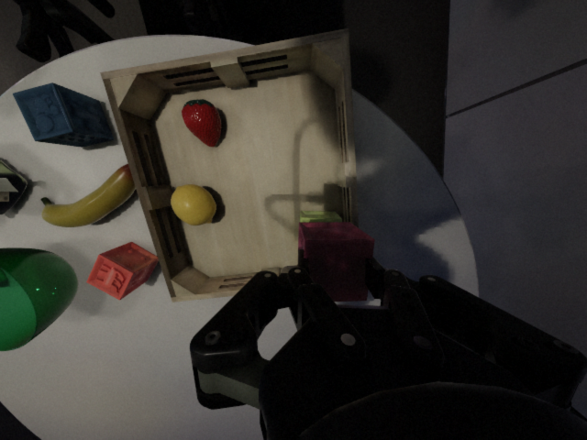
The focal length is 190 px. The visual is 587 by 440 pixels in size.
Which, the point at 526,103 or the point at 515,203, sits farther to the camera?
the point at 515,203

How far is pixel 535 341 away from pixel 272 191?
264 mm

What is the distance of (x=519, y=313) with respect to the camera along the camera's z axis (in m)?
0.697

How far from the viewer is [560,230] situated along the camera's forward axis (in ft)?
1.819

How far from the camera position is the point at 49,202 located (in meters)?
0.300

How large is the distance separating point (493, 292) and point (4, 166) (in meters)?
1.423

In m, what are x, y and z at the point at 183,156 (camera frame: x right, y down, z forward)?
(-0.162, -0.094, 0.278)

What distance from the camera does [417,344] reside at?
63 mm

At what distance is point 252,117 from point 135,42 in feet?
0.593

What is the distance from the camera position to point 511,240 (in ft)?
2.271

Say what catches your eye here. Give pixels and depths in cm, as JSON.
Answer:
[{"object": "blue block", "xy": [54, 123], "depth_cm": 22.9}, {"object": "red fruit", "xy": [199, 121], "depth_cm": 23.1}, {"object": "yellow banana", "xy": [111, 194], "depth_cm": 26.6}, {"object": "yellow fruit", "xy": [203, 206], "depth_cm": 25.2}, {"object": "orange block", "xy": [137, 262], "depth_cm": 29.2}]

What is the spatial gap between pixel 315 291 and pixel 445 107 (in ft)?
4.062

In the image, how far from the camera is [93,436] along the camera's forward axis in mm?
428

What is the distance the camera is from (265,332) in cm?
35.1

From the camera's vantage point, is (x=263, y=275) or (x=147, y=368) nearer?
(x=263, y=275)

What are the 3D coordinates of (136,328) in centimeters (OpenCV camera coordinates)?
(-29.9, 20.7, 35.7)

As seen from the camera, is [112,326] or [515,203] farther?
[515,203]

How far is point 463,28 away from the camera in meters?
0.766
